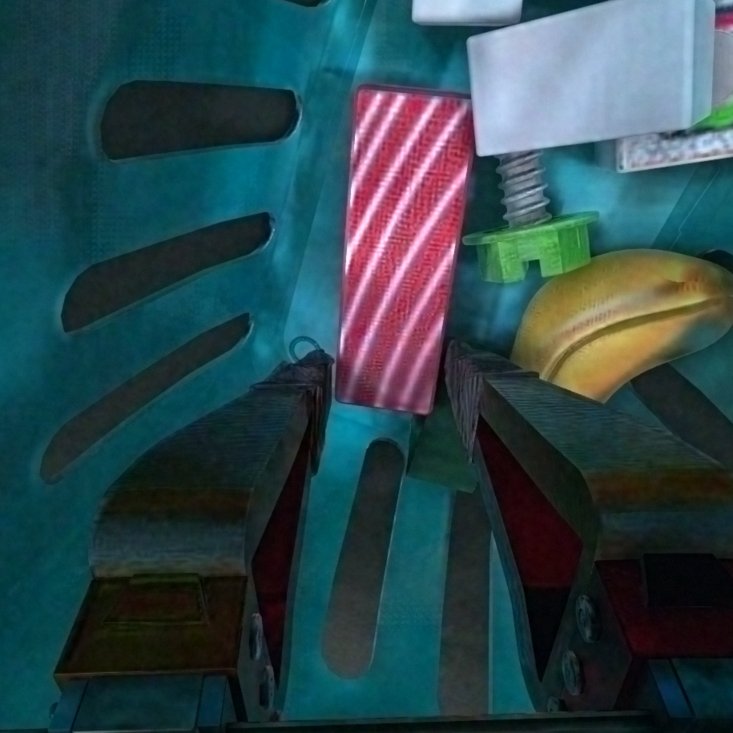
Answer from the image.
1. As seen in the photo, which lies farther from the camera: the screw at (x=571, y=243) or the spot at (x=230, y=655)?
The screw at (x=571, y=243).
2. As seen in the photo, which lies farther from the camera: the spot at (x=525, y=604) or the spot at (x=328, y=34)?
The spot at (x=328, y=34).
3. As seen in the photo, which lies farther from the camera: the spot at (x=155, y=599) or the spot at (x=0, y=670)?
The spot at (x=0, y=670).
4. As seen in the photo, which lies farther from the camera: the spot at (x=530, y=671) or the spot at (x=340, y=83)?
The spot at (x=340, y=83).
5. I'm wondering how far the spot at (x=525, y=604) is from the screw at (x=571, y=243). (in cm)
8.4 centimeters.
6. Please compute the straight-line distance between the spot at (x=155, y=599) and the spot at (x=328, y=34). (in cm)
13.3 centimeters.
